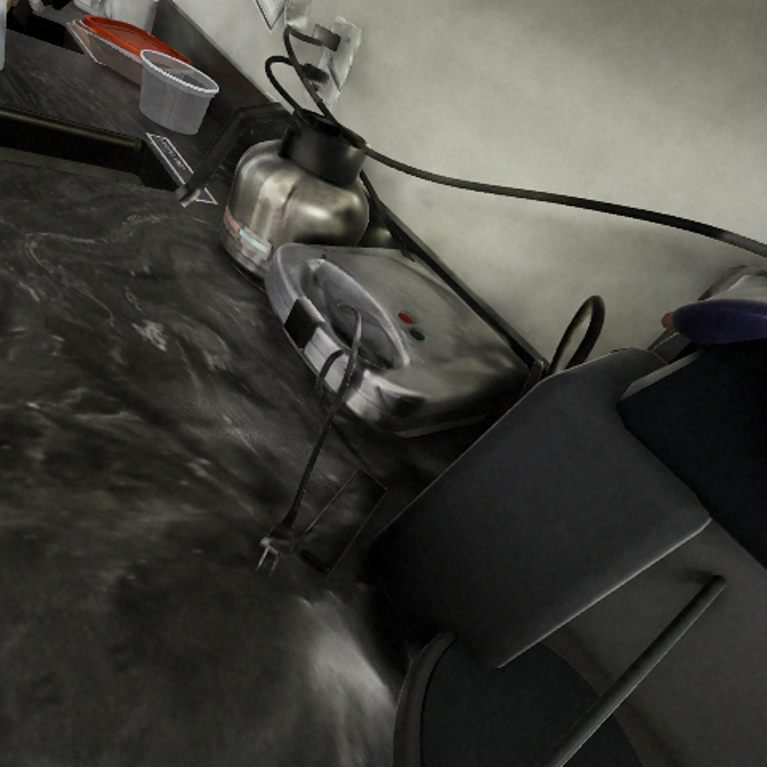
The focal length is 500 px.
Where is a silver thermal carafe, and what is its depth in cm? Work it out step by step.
Location: (323, 190)
Endpoints: (228, 257), (329, 137)
Apparent size = √((329 - 228)² + (257 - 137)²) = 157 px
Actual size ≈ 16.9 cm
Distance = focal length × actual size / apparent size = 500 × 16.9 / 157 = 53.8 cm
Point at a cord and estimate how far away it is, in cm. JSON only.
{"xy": [306, 39], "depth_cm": 66.1}
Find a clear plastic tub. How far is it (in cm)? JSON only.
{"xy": [184, 98], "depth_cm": 75.3}
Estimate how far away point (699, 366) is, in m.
0.198
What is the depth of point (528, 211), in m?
0.542
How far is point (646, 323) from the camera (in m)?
0.471
